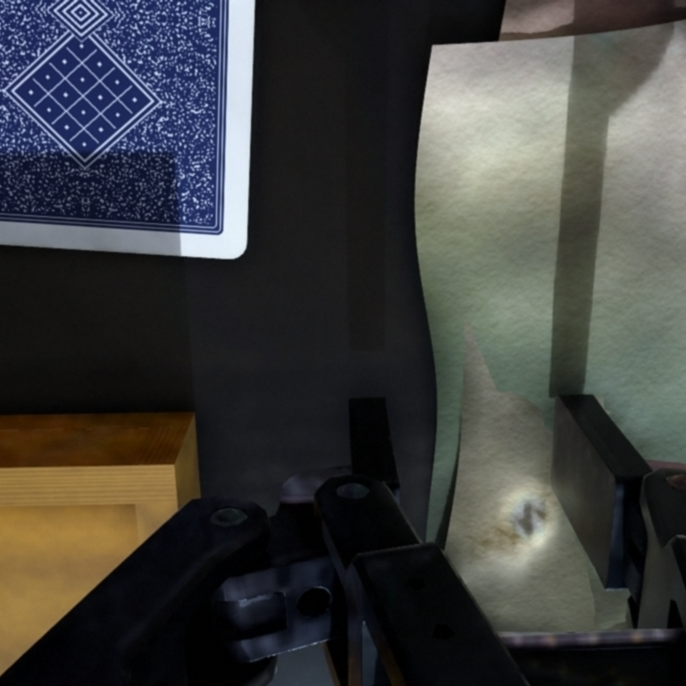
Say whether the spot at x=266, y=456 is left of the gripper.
Yes
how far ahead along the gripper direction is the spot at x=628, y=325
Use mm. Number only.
5
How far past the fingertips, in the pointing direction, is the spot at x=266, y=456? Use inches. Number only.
0.4
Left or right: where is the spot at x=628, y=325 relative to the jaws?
right
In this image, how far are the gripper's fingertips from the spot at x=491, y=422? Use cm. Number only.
0.8
